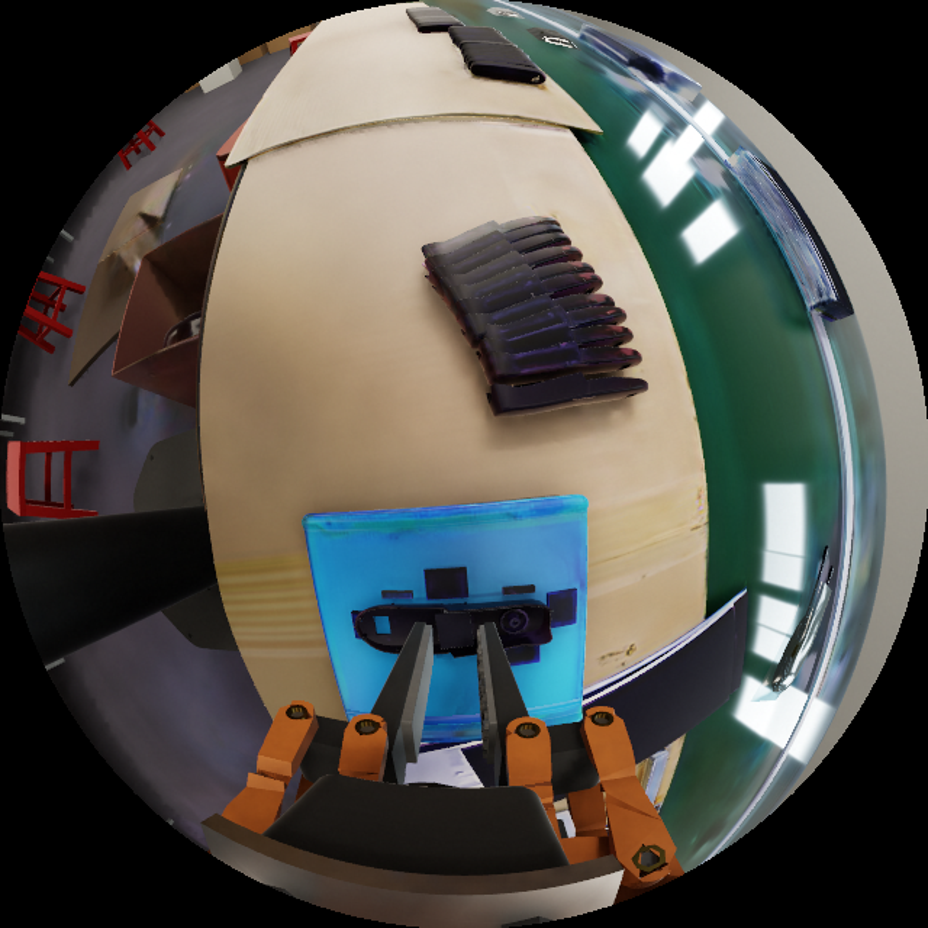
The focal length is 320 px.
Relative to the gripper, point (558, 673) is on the right.
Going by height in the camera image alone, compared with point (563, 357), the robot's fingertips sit lower.
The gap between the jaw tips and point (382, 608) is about 4 cm.
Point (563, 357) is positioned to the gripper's right.
